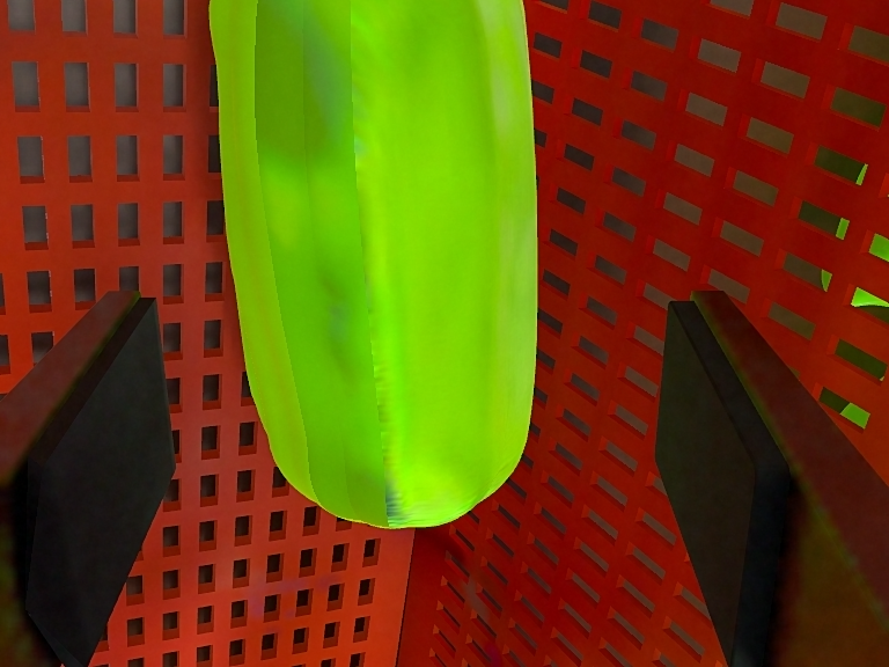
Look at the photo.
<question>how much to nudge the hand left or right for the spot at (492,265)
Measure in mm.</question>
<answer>Right 10 mm</answer>
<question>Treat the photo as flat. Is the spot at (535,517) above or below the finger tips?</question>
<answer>Below</answer>
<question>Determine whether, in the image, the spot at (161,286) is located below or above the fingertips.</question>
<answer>Above</answer>
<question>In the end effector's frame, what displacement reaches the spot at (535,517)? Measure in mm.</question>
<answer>Right 21 mm; down 54 mm; forward 51 mm</answer>
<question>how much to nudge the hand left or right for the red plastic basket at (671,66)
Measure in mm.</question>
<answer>Right 36 mm</answer>
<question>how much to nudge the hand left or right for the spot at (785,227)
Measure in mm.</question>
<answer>Right 50 mm</answer>
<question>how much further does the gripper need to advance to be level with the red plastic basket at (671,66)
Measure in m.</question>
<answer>0.035 m</answer>
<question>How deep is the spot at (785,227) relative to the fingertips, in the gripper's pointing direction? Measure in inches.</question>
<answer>0.6 in</answer>
